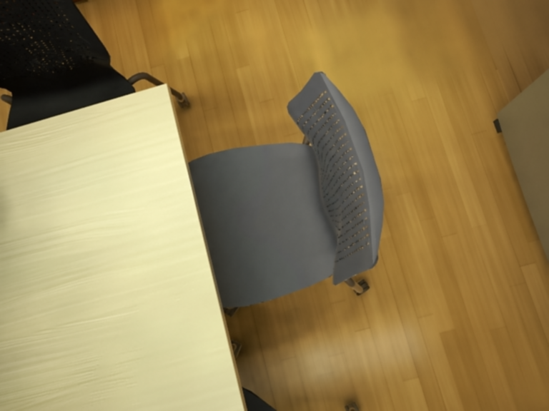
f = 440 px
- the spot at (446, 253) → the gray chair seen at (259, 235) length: 0.76 m.
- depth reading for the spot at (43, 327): 0.99 m.
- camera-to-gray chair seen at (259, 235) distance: 1.28 m.
